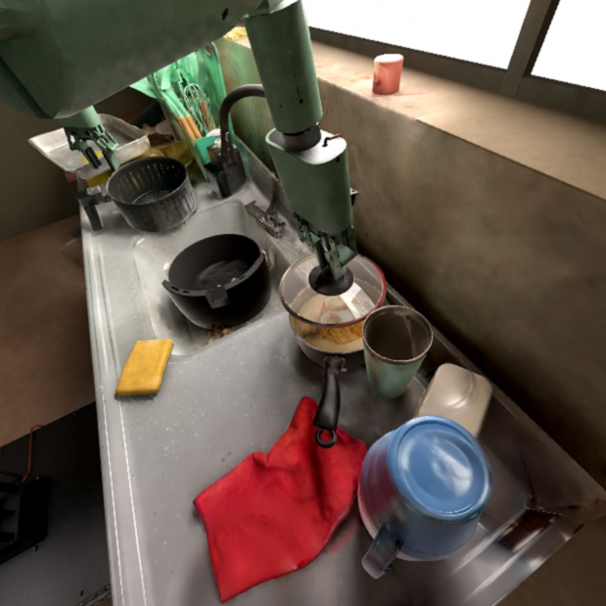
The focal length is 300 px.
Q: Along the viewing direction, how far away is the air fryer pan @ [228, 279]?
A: About 82.7 cm
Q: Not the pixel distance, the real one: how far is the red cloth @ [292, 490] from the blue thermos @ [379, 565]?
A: About 19.4 cm
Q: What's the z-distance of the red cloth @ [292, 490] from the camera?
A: About 40.7 cm
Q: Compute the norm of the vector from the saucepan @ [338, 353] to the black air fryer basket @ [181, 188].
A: About 64.5 cm
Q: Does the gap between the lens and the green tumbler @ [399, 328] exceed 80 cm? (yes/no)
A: No
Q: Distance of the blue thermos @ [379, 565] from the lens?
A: About 23.5 cm
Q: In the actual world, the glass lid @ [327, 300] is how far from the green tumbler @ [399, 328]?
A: About 11.5 cm
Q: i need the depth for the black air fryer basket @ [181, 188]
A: About 81.5 cm
